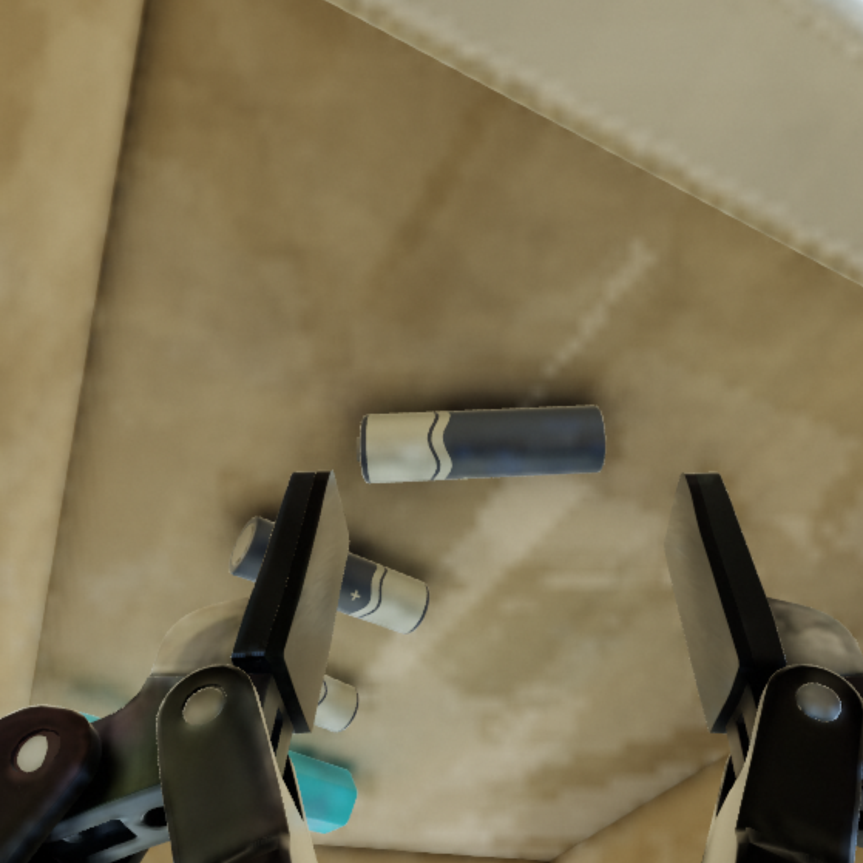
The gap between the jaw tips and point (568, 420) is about 2 cm.
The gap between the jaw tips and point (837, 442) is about 8 cm.
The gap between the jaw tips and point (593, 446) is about 2 cm.
